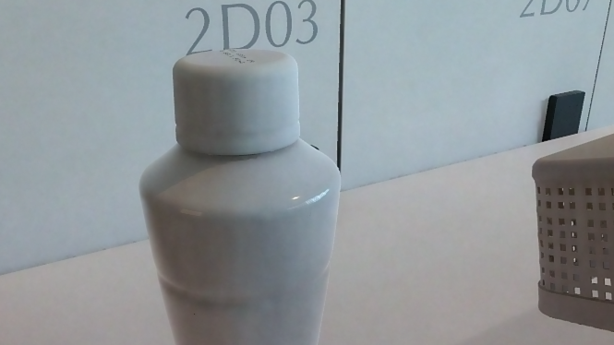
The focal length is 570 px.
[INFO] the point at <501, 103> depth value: 26 inches
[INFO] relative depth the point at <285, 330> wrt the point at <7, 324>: -6 inches
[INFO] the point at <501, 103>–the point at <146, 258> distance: 17 inches
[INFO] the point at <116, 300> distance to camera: 15 inches
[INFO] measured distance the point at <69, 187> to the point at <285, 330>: 12 inches
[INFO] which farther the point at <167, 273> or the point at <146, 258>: The point at <146, 258>
